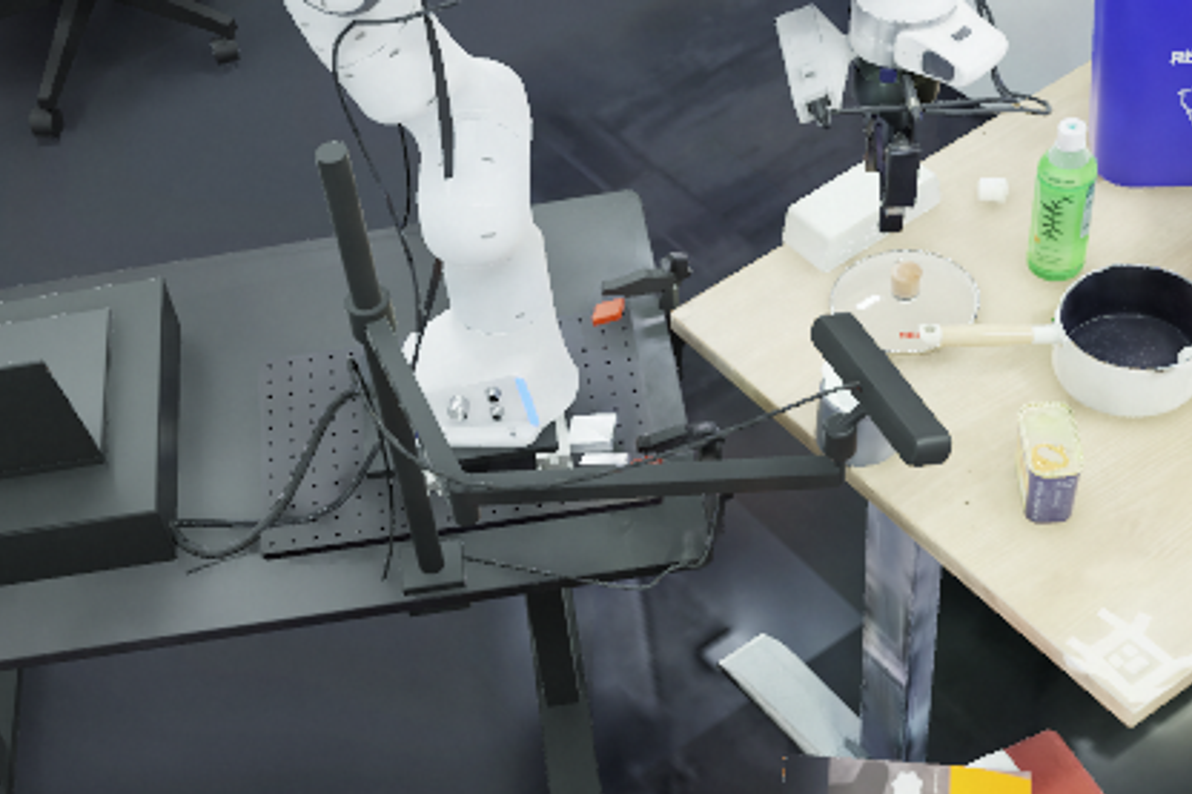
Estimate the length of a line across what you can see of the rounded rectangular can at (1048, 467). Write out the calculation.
Actual size ≈ 12.9 cm
Endpoints: (1048, 401), (1048, 524)
Size in the image = 524 − 401 = 123 px
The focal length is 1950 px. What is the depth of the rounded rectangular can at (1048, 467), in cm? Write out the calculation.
Depth = focal length × actual size / size in the image = 1950 × 12.9 / 123 = 204.5 cm
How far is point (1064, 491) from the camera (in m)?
2.008
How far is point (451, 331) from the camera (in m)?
2.147
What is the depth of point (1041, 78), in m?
3.356
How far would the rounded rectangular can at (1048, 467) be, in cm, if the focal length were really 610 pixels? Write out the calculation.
Depth = focal length × actual size / size in the image = 610 × 12.9 / 123 = 64.0 cm
